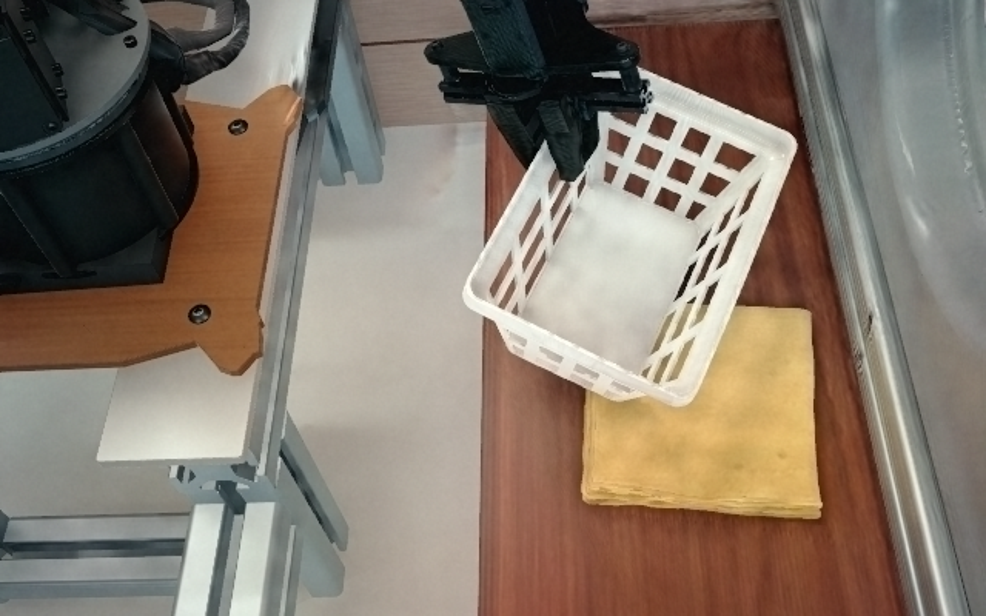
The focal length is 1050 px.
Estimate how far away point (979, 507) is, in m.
0.366
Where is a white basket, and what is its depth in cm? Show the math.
Position in the image: (587, 331)
Endpoints: (564, 378), (689, 89)
Size in pixels = √((689 - 564)² + (378 - 89)²) = 315 px
Actual size ≈ 14.6 cm
Distance = focal length · actual size / size in pixels = 1050 · 14.6 / 315 = 48.7 cm
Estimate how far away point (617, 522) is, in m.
0.453
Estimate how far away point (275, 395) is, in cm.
43.3
